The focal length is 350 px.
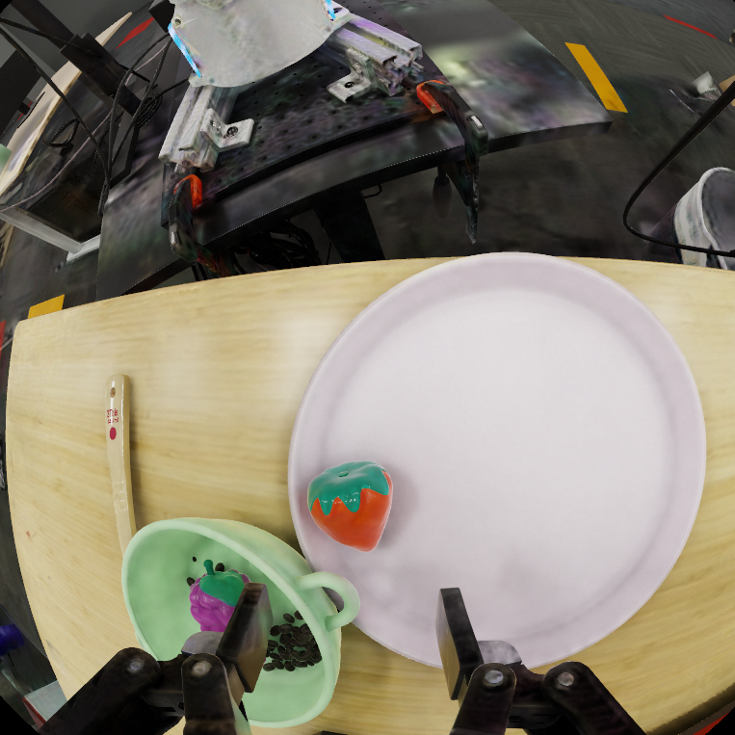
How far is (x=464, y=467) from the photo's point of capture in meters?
0.184

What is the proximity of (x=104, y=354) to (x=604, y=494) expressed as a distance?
406mm

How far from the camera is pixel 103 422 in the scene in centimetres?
25.1

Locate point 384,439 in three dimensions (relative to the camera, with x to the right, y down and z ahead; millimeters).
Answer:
(10, 41, 196)

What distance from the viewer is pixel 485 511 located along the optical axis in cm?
17.8

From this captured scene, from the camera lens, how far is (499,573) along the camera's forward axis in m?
0.170

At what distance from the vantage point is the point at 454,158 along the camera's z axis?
264mm

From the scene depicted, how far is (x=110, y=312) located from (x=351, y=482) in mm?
282

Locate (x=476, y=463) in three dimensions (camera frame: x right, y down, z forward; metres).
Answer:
(0.060, 0.054, 0.183)

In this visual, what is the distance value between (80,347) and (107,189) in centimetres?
22.8

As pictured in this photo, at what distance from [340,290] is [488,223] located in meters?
1.012

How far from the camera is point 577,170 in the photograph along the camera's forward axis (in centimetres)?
98.6

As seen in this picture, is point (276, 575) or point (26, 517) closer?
point (276, 575)

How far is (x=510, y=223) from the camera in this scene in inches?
40.07

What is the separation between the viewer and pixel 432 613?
17.4 centimetres

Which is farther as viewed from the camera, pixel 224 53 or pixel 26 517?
pixel 26 517

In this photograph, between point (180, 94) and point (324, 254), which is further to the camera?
point (324, 254)
